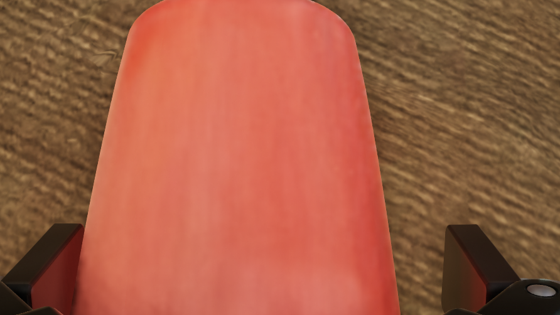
* **range to the point at (116,250) (mm):** 141
* **the point at (506,241) camera distance (mm):** 204
* **distance from camera to the point at (412,21) (mm):** 212
* **the point at (26,245) distance from the point at (412,21) (mm):** 129
* **the point at (518,213) z distance from camera (mm):** 206
* **the point at (518,213) / the point at (506,241) distance (mm):** 9
* **the point at (33,68) observed depth (mm):** 210
